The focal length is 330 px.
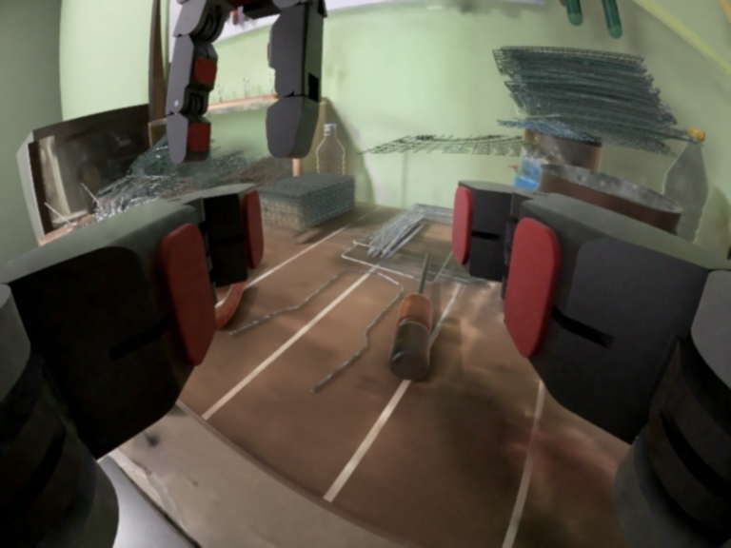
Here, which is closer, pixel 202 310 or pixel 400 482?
pixel 202 310

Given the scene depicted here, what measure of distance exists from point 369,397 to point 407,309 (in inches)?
2.91

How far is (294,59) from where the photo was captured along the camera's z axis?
0.760 ft

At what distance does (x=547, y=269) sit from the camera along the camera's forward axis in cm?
6.6

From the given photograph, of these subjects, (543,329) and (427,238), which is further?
(427,238)

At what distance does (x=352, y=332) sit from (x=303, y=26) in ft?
0.861

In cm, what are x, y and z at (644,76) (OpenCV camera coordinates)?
(28.1, -19.9, 20.3)

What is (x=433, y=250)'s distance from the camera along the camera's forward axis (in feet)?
1.309

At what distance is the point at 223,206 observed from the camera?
120 mm

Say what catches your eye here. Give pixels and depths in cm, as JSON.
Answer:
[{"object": "screwdriver", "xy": [417, 356], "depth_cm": 20.1}]

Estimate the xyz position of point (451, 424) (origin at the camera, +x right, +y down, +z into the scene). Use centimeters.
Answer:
(5.2, 9.1, 18.0)

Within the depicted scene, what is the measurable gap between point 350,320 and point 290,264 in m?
0.123

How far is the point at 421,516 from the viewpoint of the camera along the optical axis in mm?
129

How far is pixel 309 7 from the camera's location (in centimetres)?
21.6

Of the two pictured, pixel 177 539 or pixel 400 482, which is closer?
pixel 400 482

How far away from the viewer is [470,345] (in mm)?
244

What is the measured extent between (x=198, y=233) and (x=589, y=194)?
0.685 ft

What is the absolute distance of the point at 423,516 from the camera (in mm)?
129
